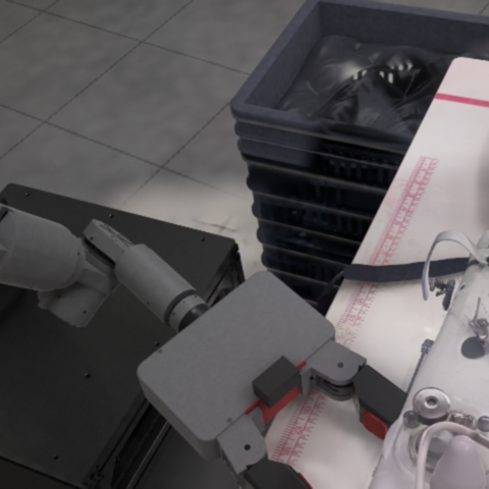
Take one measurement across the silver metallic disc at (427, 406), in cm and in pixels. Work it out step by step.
Real span ≈ 2.5 cm
Endpoints: (412, 406), (450, 406)
Span in pixels = 450 - 412 = 38 px
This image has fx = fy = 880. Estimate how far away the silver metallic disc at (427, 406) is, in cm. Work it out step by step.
Distance from the camera = focal length * real span / span in pixels = 880 * 2.5 / 38 = 57.9 cm
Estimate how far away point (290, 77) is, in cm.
176.5
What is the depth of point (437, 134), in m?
1.18
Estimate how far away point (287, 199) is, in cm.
169.1
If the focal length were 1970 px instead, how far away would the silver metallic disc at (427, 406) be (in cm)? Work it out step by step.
Distance from the camera = focal length * real span / span in pixels = 1970 * 2.5 / 38 = 129.6 cm
